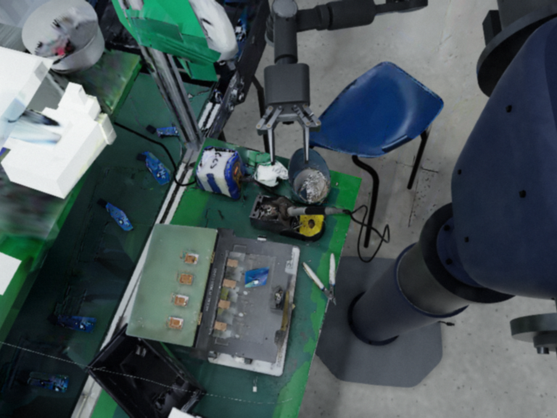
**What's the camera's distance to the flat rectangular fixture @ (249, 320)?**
849 mm.

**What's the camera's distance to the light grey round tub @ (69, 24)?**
739 mm.

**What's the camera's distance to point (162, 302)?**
844 mm.

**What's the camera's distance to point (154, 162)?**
1113 mm.

